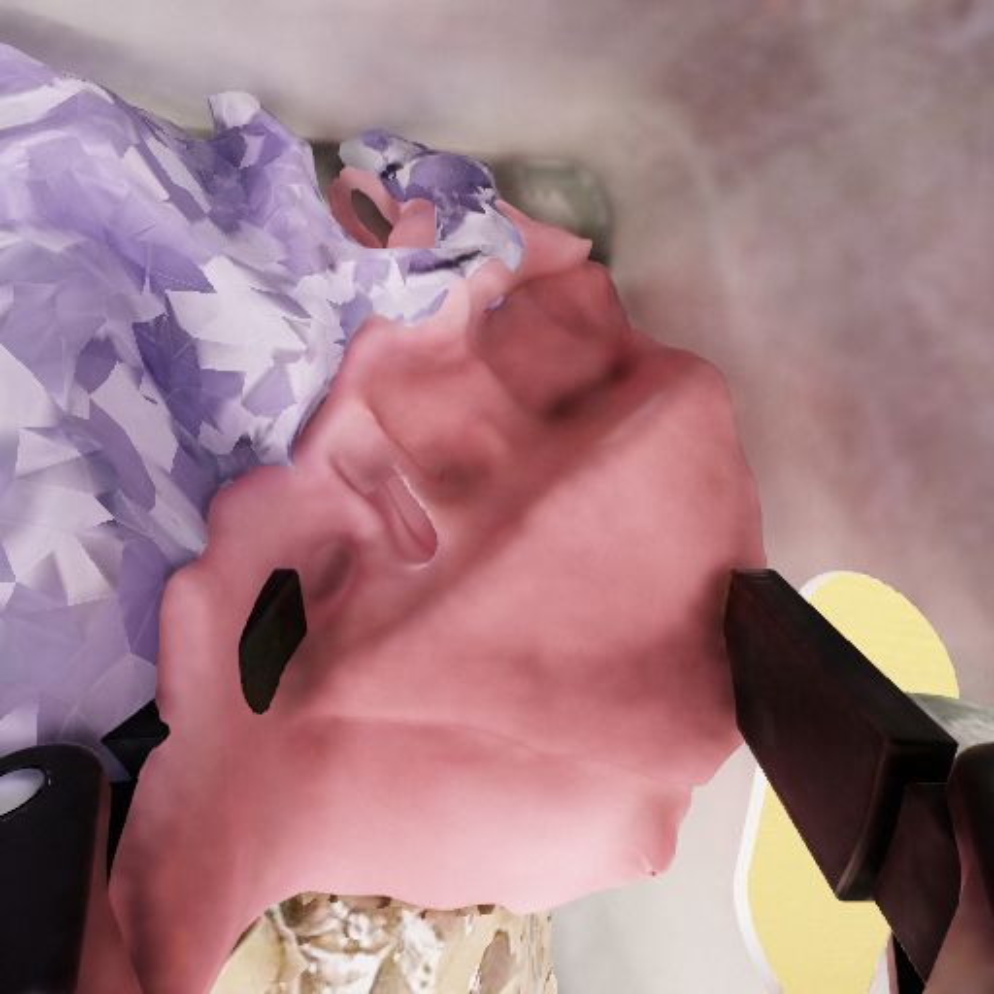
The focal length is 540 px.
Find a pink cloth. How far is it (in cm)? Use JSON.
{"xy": [511, 641], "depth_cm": 7.9}
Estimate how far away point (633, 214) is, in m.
0.152
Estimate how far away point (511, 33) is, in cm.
9.1
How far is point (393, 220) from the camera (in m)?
0.151
